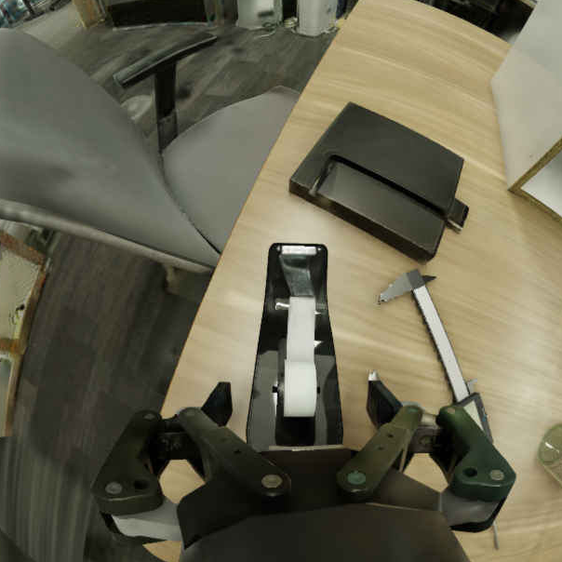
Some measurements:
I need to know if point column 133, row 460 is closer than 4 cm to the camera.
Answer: no
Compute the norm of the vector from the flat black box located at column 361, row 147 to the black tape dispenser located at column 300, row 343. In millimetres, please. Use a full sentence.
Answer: The estimated distance from the black tape dispenser located at column 300, row 343 to the flat black box located at column 361, row 147 is 213 mm.
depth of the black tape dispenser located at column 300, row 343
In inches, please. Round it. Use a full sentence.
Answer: The camera is separated from the black tape dispenser located at column 300, row 343 by 8 in.
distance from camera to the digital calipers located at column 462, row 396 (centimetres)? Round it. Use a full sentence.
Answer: Along the camera's viewing axis, the digital calipers located at column 462, row 396 is 22 cm out.
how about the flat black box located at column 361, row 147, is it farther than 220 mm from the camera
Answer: yes
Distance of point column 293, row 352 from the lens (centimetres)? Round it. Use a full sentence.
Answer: In camera coordinates, point column 293, row 352 has a depth of 19 cm.
